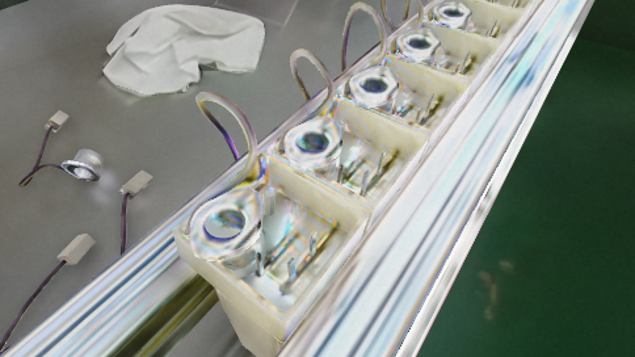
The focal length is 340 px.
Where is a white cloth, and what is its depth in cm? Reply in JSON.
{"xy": [210, 38], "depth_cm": 46.2}
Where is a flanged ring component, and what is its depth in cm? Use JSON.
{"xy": [238, 238], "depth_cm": 10.8}
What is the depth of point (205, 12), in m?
0.476
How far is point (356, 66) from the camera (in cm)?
21.4
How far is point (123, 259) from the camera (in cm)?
13.1
